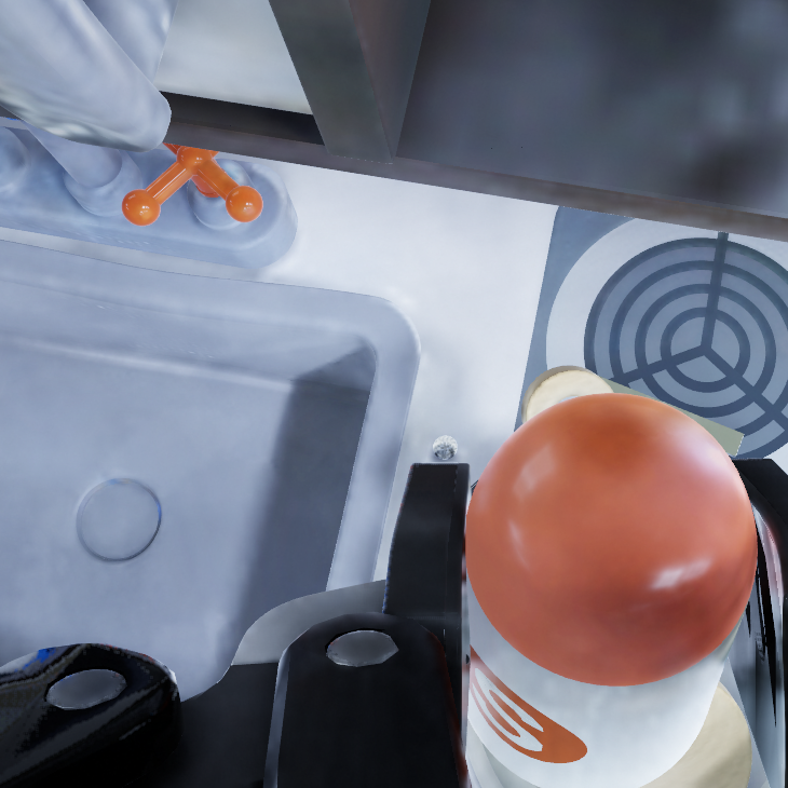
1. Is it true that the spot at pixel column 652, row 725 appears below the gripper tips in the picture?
Yes.
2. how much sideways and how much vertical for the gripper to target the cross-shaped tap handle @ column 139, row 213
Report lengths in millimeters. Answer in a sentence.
Aiming the tool tip at the cross-shaped tap handle @ column 139, row 213 without moving forward requires 132 mm left and 11 mm up.
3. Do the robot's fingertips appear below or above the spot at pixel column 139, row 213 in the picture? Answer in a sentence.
The robot's fingertips appear below the spot at pixel column 139, row 213 in the picture.
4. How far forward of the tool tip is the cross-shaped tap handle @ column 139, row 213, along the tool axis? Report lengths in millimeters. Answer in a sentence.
For the fingertips to be even with the cross-shaped tap handle @ column 139, row 213, the arm must advance 226 mm.
